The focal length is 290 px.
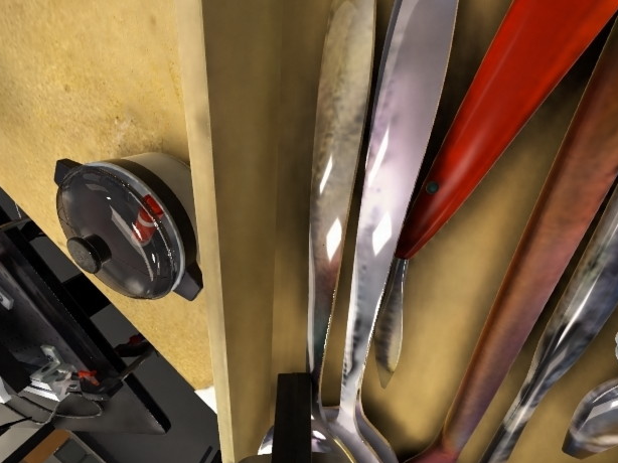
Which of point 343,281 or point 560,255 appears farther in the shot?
point 343,281

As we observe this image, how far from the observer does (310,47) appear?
0.087m

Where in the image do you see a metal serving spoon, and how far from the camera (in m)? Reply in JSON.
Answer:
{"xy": [348, 103], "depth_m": 0.080}

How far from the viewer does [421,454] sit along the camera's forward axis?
0.446 ft

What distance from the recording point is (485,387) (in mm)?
104

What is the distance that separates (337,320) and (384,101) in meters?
0.088

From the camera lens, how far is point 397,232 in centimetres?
8.0

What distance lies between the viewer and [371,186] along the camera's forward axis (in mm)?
81

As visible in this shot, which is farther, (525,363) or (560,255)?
(525,363)

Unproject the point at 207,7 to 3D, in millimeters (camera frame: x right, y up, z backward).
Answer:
(-20, 44, -58)

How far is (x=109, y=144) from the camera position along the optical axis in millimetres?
293

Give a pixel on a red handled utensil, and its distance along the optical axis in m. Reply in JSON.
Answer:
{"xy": [518, 84], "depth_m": 0.066}

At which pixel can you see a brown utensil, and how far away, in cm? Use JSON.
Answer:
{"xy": [598, 158], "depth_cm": 6.8}

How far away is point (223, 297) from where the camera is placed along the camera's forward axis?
0.090 m

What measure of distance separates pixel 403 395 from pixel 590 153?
113 mm

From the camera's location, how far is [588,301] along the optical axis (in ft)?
0.268

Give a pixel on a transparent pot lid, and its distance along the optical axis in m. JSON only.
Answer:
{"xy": [127, 248], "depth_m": 0.218}

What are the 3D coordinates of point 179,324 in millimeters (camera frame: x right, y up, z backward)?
(-169, -121, -381)

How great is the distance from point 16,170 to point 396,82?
0.485 meters

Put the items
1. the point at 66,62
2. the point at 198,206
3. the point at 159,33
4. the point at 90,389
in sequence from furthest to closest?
the point at 90,389 > the point at 66,62 > the point at 159,33 > the point at 198,206

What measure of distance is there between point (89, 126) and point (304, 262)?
301 mm
